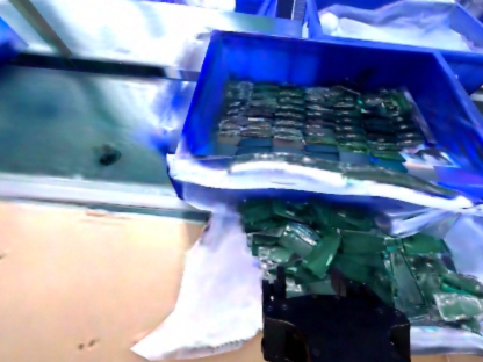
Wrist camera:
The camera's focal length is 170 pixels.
[INFO] required lateral move for the spot at (x=138, y=272): left
[INFO] the green cover at (x=399, y=262) horizontal side vs hand: right
[INFO] end effector tip to the spot at (x=432, y=272) distance: 27.6 cm
[INFO] delta to the spot at (x=361, y=215) (gripper frame): 14.4 cm right / 3.8 cm up / 16.8 cm forward
[INFO] side offset from the gripper to the white plastic bag at (x=230, y=274): 10.4 cm left
[INFO] forward gripper travel left to the green cover at (x=399, y=262): 12.3 cm
[INFO] the white plastic bag at (x=230, y=274) forward separation from the jaw tips along the gripper's axis: 12.0 cm
